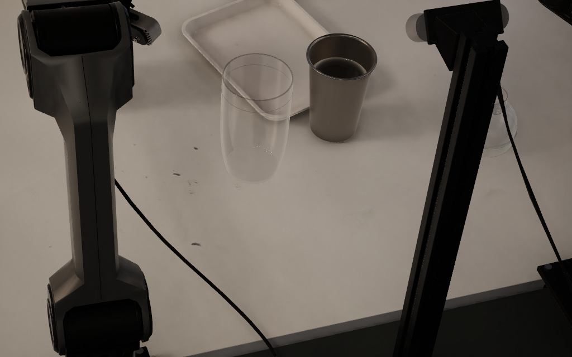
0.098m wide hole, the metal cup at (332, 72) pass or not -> yes
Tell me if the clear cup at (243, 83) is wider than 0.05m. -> yes
